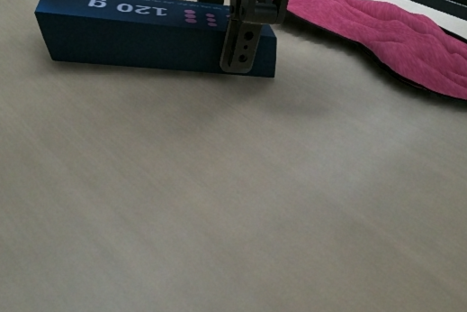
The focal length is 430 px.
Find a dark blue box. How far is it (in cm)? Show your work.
Location: (169, 39)
Opposite edges: (37, 21), (276, 41)
Span in the image = √((276 - 37)² + (41 - 21)²) = 240 px
Real span ≈ 15.7 cm
Depth = focal length × real span / span in the image = 430 × 15.7 / 240 = 28.1 cm
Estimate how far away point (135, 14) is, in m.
0.280
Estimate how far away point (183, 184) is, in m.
0.202
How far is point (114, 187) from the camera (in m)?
0.192
